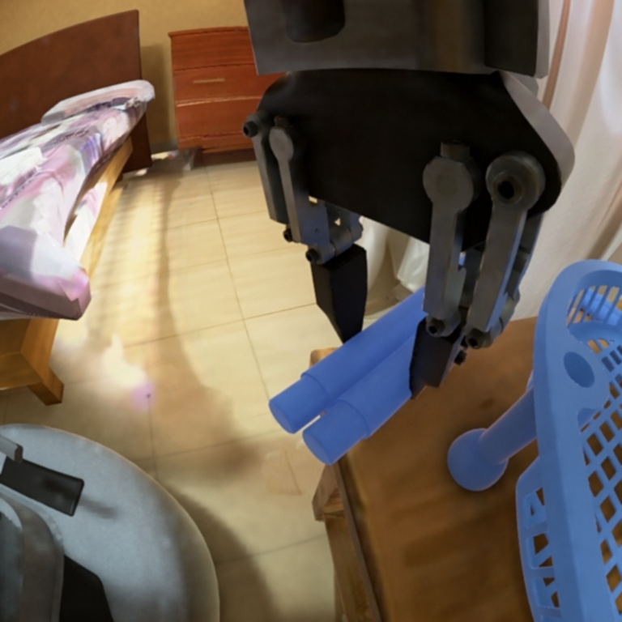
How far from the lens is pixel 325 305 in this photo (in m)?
0.139

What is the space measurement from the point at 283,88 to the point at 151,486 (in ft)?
1.642

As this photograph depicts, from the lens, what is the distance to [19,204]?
0.954 ft

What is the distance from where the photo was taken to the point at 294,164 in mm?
87

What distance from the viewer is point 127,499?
1.073 ft

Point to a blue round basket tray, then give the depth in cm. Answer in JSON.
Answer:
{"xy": [563, 368], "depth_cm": 9.8}

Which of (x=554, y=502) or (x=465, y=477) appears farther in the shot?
(x=465, y=477)

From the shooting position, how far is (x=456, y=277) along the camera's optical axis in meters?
0.071

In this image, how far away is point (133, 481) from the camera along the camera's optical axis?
36.0 cm

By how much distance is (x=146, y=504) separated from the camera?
0.336 metres

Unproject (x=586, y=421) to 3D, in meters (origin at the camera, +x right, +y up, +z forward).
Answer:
(0.112, -0.045, 0.090)

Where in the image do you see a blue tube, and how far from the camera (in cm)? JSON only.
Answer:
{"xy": [325, 432], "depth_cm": 11.3}

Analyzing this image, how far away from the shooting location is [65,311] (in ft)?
1.015

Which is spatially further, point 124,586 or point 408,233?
point 124,586

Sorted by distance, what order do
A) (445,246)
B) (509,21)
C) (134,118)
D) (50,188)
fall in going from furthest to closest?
(134,118) > (50,188) > (445,246) > (509,21)

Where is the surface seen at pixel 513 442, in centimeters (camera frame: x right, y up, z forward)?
(10.1, -6.6, 12.7)

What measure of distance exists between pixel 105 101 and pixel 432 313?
148.3 cm

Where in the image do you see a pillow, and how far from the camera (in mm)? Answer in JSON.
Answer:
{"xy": [80, 104], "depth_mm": 878}

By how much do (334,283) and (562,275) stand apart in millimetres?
142

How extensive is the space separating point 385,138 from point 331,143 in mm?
18

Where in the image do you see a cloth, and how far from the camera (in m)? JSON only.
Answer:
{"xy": [14, 178], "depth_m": 0.320}
